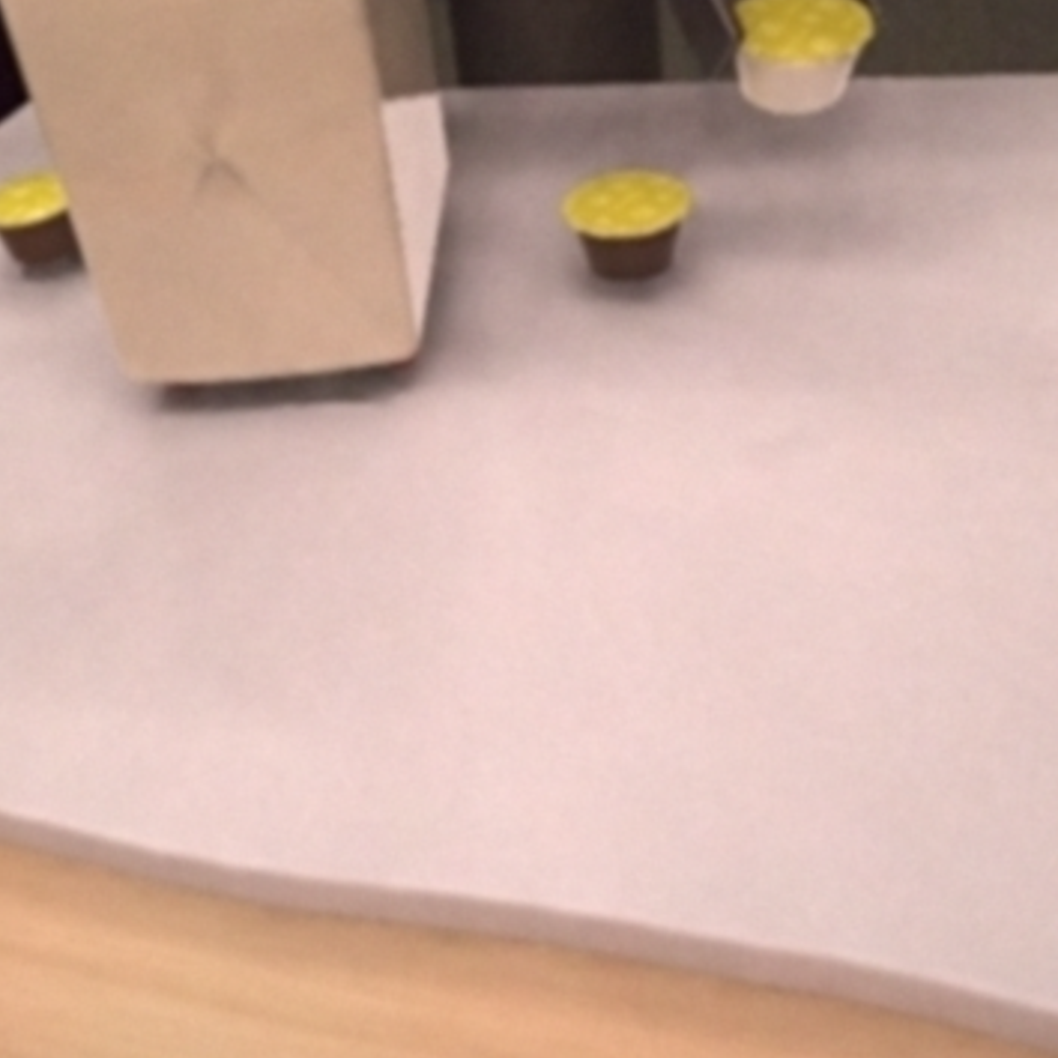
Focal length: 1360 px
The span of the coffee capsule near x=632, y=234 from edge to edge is 0.043 m.
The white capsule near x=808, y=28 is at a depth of 0.500 m.
